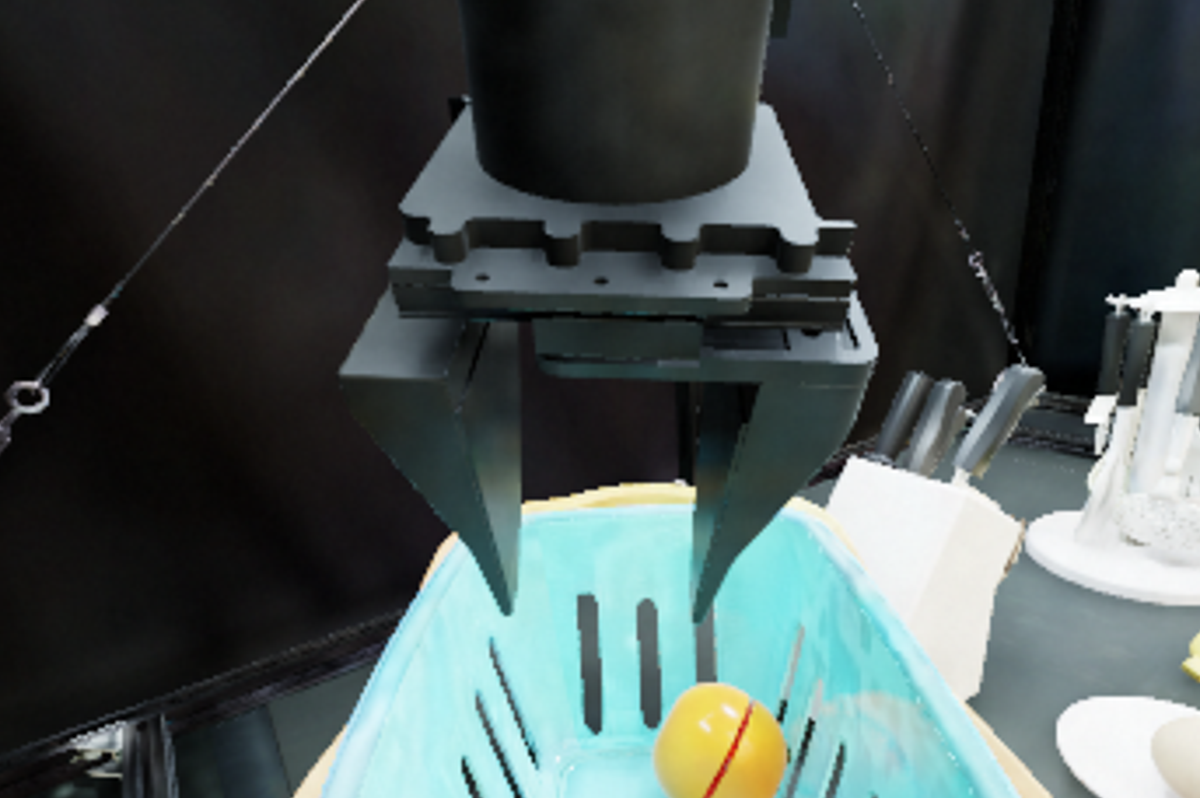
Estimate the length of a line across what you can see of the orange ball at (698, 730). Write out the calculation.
Physical span: about 5.6 cm
Edges: (665, 797), (723, 682)
Span in the image = sqrt((723 - 665)^2 + (797 - 682)^2) = 129 px
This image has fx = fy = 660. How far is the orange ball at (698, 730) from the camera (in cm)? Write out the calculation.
Distance from the camera = focal length * physical span / span in the image = 660 * 5.6 / 129 = 28.7 cm
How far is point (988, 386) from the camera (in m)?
0.914
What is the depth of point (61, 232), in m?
0.329
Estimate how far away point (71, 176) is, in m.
0.328
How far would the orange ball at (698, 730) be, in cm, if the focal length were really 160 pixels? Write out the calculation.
Distance from the camera = focal length * physical span / span in the image = 160 * 5.6 / 129 = 6.9 cm
